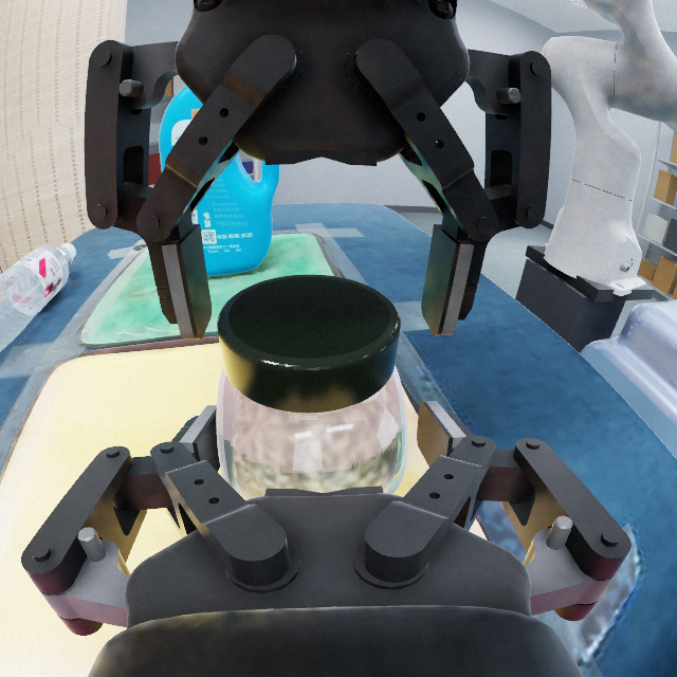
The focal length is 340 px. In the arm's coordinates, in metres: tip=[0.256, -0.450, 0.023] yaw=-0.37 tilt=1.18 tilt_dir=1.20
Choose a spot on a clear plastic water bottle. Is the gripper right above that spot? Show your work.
Clear plastic water bottle: pixel (25, 295)
Spot straight below the gripper: (322, 470)
Gap right in the image ~ -0.328 m
Gap up in the image ~ 0.157 m
Image right, in the arm's axes = (cos(yaw), sin(yaw)) = (cos(-0.37), sin(-0.37)) = (0.932, -0.362)
Image up, in the arm's axes = (-sin(yaw), cos(yaw)) = (0.362, 0.932)
Move = gap right * image right + gap up * image up = -0.328 * (0.932, -0.362) + 0.157 * (0.362, 0.932) = (-0.249, 0.265) m
Target = tip + move = (0.256, -0.450) + (-0.249, 0.265) = (0.007, -0.185) m
Distance to move = sqrt((-0.249)**2 + 0.265**2) = 0.364 m
Lined up (within 0.02 m)? 0.364 >= 0.02, so no
